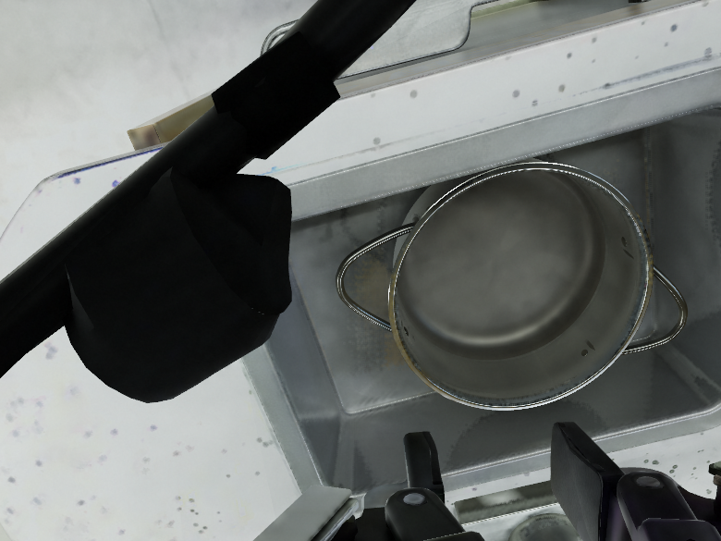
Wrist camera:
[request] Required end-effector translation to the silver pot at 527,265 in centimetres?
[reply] Reaching the silver pot at 527,265 means the fingers travel 5.7 centimetres to the right, 3.5 centimetres up and 18.4 centimetres forward.
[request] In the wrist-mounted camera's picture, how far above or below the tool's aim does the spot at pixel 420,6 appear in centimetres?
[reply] In the tool frame, the up-or-down offset from the tool line to the spot at pixel 420,6 is 17.7 centimetres up.
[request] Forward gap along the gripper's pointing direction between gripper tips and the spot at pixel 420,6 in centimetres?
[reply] The gripper's remaining advance to be level with the spot at pixel 420,6 is 21.1 centimetres.
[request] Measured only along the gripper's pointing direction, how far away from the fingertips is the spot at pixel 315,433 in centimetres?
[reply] The forward offset of the spot at pixel 315,433 from the gripper's fingertips along the gripper's axis is 15.0 centimetres.
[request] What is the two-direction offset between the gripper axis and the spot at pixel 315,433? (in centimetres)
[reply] Aligning the claw with the spot at pixel 315,433 in the gripper's own frame takes 6.6 centimetres to the left and 5.3 centimetres down.
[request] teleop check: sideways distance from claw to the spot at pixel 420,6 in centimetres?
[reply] The left/right displacement of the spot at pixel 420,6 relative to the tool tip is 0.5 centimetres to the left.
